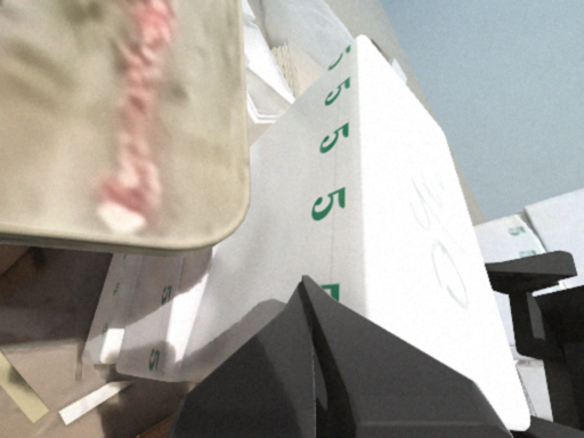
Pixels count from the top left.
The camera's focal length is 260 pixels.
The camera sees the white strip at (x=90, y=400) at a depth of 41 centimeters.
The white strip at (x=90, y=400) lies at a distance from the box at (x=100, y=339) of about 16 centimeters.
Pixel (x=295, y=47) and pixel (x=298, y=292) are 110 centimeters apart.
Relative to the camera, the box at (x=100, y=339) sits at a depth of 34 centimeters.
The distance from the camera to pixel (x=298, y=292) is 9 centimeters.
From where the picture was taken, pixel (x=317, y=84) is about 23 centimeters away.
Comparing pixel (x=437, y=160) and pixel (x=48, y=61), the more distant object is pixel (x=437, y=160).
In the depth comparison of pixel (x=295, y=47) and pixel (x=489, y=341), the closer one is pixel (x=489, y=341).
